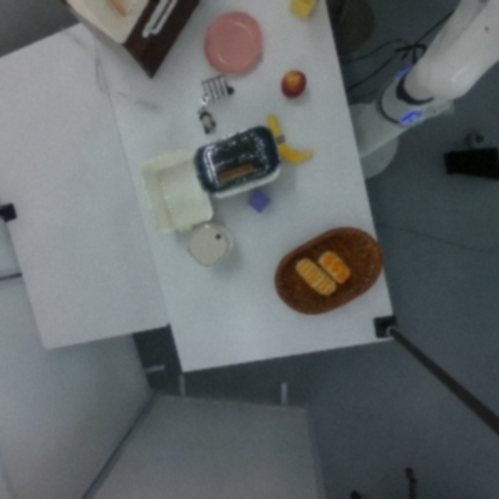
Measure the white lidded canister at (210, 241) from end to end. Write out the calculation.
Real size ≈ 14.1 cm
Opposite edges: (194, 259), (224, 228)
Size in the image = √((224 - 194)² + (259 - 228)²) = 43 px
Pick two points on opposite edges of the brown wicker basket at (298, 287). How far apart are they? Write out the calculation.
Real size ≈ 35.8 cm
Opposite edges: (278, 296), (379, 246)
Size in the image = √((379 - 278)² + (296 - 246)²) = 113 px
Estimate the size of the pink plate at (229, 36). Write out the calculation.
Real size ≈ 19.6 cm
Opposite edges: (203, 42), (261, 42)
Size in the image = 261 - 203 = 58 px
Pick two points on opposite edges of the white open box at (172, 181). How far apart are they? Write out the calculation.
Real size ≈ 26.4 cm
Opposite edges: (162, 152), (188, 229)
Size in the image = √((188 - 162)² + (229 - 152)²) = 81 px
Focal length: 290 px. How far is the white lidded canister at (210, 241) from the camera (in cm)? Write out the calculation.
Depth = focal length × real size / size in the image = 290 × 14.1 / 43 = 95.1 cm
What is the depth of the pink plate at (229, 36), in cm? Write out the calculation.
Depth = focal length × real size / size in the image = 290 × 19.6 / 58 = 98.0 cm
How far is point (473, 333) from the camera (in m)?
1.651
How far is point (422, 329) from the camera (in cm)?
169.6
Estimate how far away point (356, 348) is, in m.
1.773
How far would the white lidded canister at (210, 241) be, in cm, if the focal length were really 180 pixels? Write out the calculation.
Depth = focal length × real size / size in the image = 180 × 14.1 / 43 = 59.0 cm
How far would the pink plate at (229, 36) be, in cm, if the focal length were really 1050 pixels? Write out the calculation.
Depth = focal length × real size / size in the image = 1050 × 19.6 / 58 = 354.8 cm
